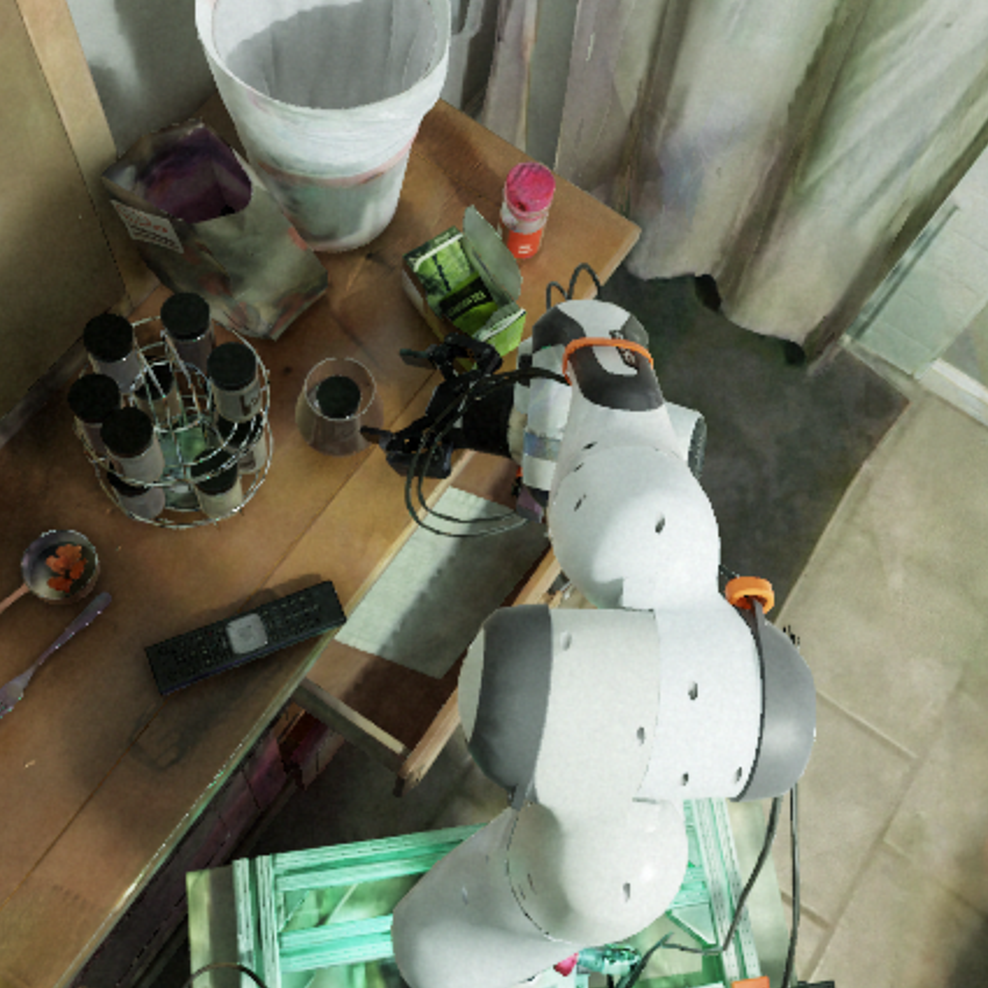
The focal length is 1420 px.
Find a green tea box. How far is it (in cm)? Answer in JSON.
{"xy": [447, 308], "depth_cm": 156.4}
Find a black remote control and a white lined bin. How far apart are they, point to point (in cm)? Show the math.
Black remote control: at (319, 603), depth ≈ 143.5 cm
White lined bin: at (333, 33), depth ≈ 153.6 cm
Gap in the image plane ≈ 59.8 cm
Depth gap = 153.6 - 143.5 = 10.1 cm
Distance = √(gap in the image plane² + depth gap²) = √(59.8² + 10.1²) = 60.6 cm
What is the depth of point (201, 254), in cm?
141.4
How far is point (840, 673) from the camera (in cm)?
245.0
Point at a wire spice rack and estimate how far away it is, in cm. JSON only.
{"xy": [189, 445], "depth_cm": 150.0}
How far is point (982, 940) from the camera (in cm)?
230.4
